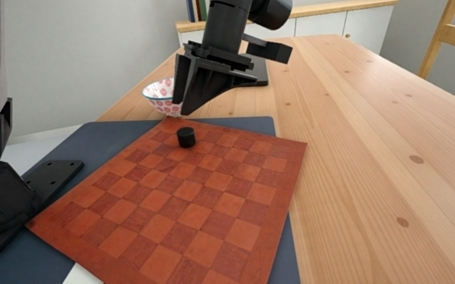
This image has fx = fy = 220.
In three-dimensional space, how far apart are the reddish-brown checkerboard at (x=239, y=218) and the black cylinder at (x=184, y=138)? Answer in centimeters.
16.0

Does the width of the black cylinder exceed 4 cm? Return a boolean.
false

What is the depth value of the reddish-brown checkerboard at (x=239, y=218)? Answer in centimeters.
23.7

